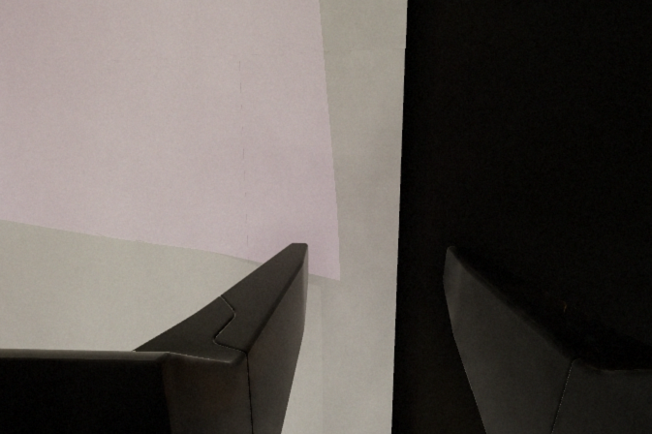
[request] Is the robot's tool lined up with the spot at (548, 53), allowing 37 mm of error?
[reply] no
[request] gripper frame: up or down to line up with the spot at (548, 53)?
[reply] Shift up.
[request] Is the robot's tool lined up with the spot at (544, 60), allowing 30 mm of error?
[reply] no
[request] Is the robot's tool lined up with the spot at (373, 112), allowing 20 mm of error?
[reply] no
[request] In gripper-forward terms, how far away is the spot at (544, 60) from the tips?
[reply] Around 1.4 cm to go.
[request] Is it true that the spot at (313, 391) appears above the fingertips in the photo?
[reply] No.
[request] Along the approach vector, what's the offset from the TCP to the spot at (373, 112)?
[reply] The spot at (373, 112): 1.9 cm.
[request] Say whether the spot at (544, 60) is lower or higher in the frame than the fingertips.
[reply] In the frame, the spot at (544, 60) appears higher than the fingertips.
